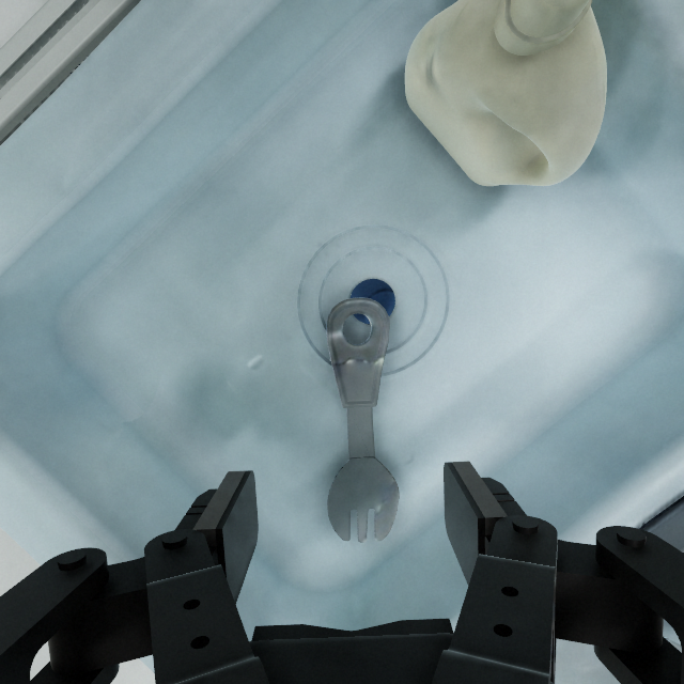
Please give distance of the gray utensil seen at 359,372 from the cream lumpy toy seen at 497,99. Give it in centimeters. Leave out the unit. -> 11.4
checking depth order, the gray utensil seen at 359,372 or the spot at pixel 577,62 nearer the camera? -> spot at pixel 577,62
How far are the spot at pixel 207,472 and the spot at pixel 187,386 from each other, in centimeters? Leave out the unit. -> 3.7
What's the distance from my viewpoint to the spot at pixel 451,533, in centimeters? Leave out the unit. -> 14.4
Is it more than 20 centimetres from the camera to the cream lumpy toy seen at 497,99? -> No.
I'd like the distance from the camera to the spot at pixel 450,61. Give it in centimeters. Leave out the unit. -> 12.5
